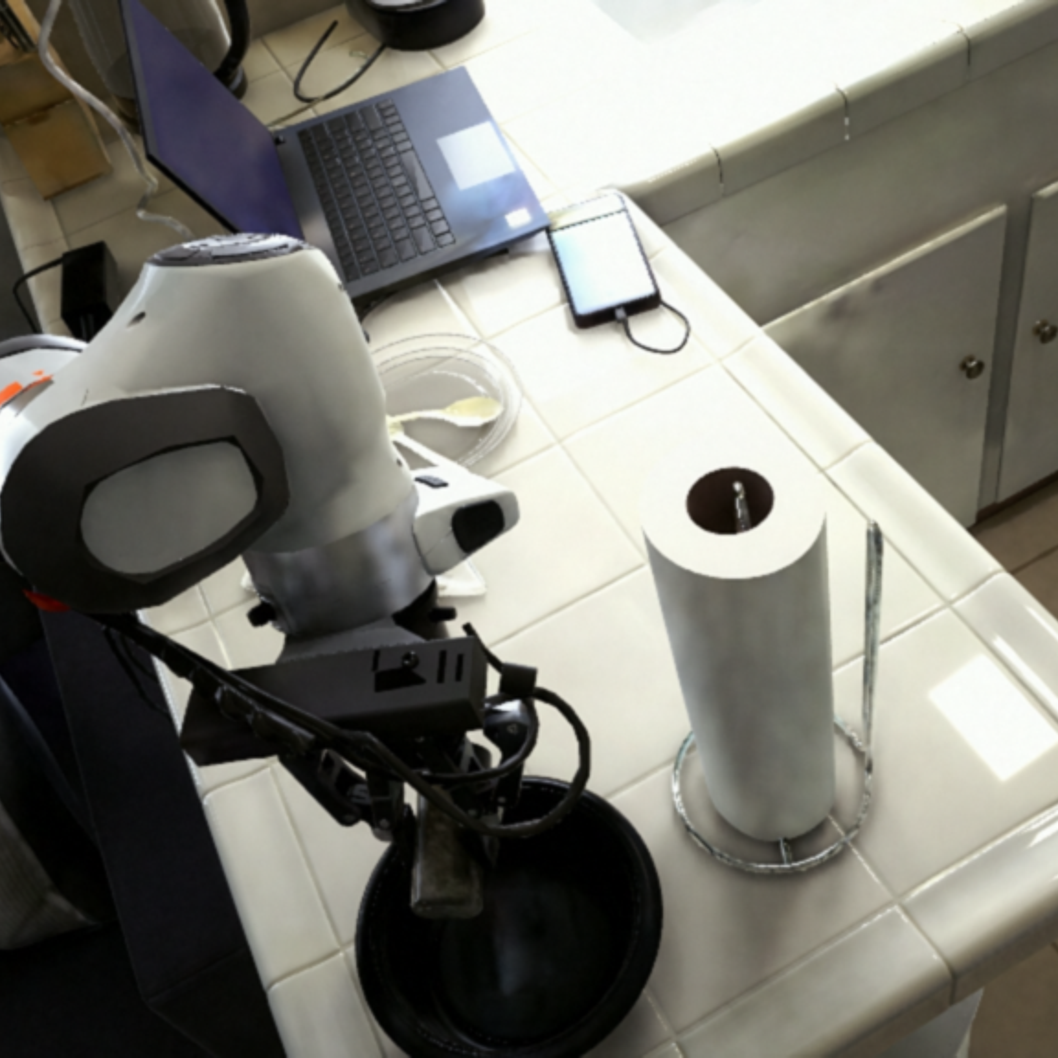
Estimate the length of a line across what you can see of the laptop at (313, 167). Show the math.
True size ≈ 36.9 cm
Opposite edges: (141, 133), (547, 215)
Size in the image = √((547 − 141)² + (215 − 133)²) = 414 px
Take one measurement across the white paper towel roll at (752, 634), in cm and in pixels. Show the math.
True size ≈ 8.6 cm
Opposite edges: (672, 653), (830, 616)
Size in the image = √((830 − 672)² + (653 − 616)²) = 162 px
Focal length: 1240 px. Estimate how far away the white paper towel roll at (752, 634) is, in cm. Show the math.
Depth = focal length × true size ÷ size in the image = 1240 × 8.6 ÷ 162 = 65.8 cm
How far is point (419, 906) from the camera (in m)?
0.661
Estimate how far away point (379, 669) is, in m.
0.534
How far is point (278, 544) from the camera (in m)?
0.551
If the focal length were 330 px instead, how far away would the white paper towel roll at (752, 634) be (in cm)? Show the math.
Depth = focal length × true size ÷ size in the image = 330 × 8.6 ÷ 162 = 17.5 cm
